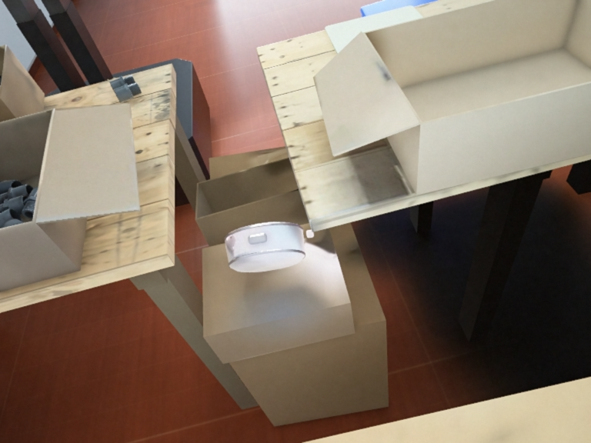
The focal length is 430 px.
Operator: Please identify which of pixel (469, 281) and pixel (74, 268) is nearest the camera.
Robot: pixel (74, 268)
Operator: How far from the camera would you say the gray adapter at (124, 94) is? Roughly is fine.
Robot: 77 cm
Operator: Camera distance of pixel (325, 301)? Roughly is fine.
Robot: 58 cm
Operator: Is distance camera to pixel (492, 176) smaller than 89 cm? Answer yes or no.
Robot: yes
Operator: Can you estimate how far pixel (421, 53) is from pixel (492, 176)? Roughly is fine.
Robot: 23 cm
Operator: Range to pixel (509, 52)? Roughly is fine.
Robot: 66 cm
